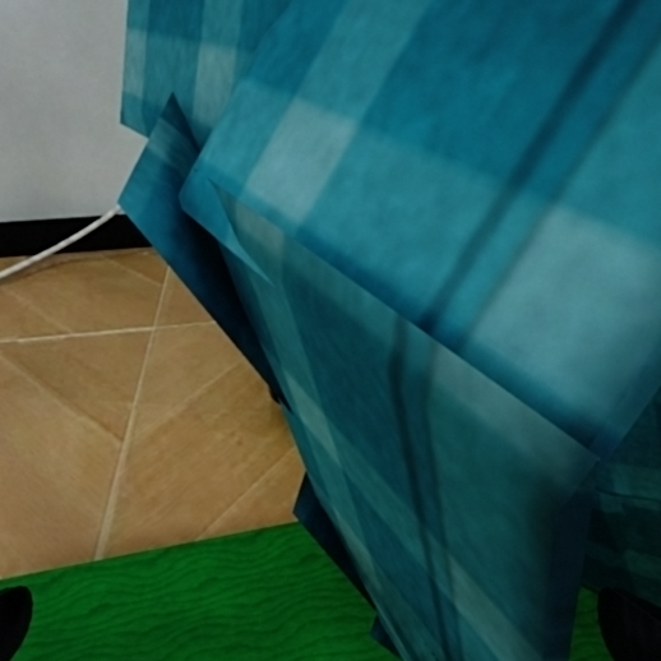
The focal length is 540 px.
Compared with the spot at pixel (310, 636), is the spot at pixel (107, 294) closer to the camera? (yes/no)
=> No
If you measured straight from the spot at pixel (310, 636) to the spot at pixel (143, 274) with a ruler, what would you get? Reply in plain English.
=> Best guess: 63.6 centimeters.
How much distance separates the camera from the spot at pixel (329, 411)? Reply in plain English.
=> Approximately 7.6 centimeters.
Out of the spot at pixel (143, 274) and the spot at pixel (532, 497), which one is the farther away? Reply in plain English.
=> The spot at pixel (143, 274) is more distant.
